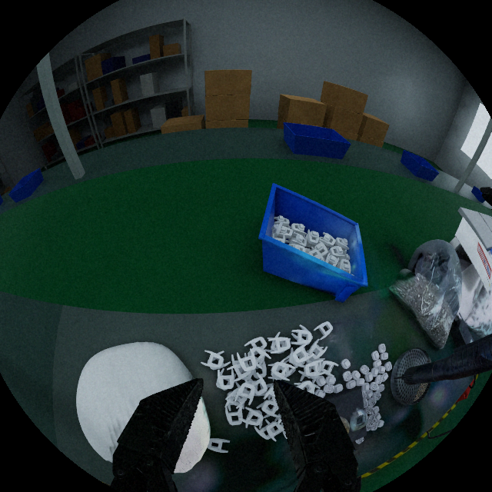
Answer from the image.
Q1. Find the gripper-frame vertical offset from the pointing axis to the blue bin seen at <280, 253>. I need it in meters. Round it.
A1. up: 0.09 metres

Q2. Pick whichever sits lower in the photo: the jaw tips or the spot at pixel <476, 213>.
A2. the jaw tips

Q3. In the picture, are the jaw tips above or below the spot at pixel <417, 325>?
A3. below

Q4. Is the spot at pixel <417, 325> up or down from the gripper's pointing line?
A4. down

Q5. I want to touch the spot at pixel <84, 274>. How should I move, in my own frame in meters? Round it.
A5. left: 0.35 metres, up: 0.04 metres, forward: 0.19 metres

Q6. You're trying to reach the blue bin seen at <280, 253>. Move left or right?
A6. right

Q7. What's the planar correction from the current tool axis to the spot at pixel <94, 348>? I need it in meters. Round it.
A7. left: 0.26 metres, down: 0.08 metres

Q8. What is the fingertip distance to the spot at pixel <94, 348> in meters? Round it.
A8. 0.29 metres

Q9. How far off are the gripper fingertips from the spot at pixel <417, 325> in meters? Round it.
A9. 0.40 metres

